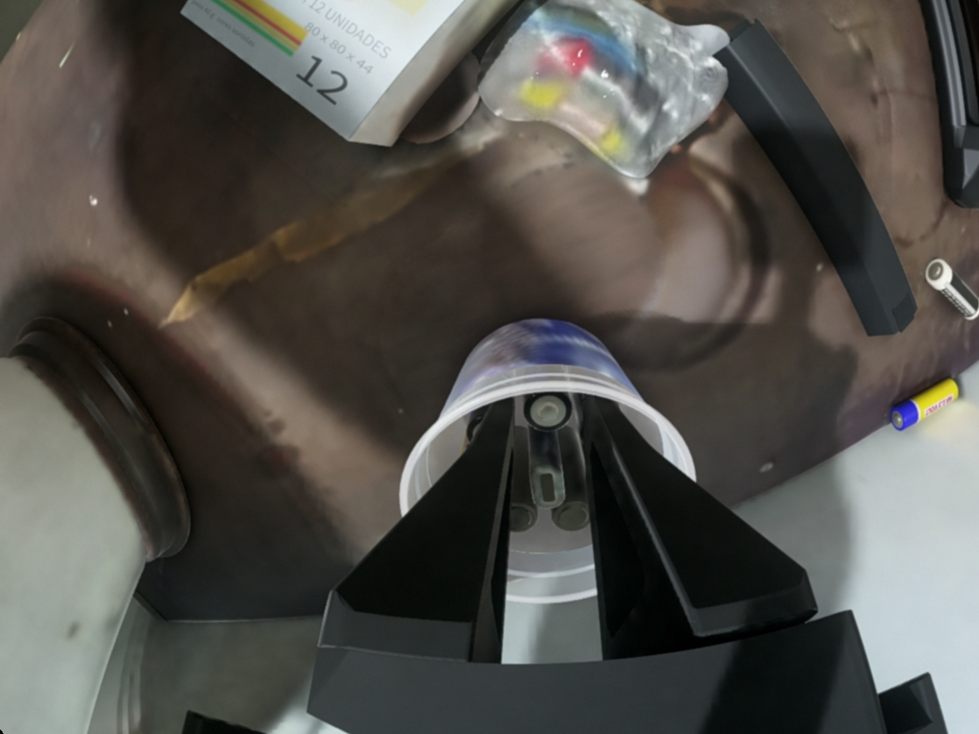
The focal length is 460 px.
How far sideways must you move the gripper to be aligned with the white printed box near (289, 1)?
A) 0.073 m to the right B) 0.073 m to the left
B
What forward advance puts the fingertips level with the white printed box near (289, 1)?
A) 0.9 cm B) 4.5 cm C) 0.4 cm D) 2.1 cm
B
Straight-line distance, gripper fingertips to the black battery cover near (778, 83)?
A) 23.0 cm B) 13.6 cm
B
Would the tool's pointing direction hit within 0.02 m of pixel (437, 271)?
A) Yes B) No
B
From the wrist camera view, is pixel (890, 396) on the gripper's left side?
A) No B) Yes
A
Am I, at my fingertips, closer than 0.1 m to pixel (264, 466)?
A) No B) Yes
A
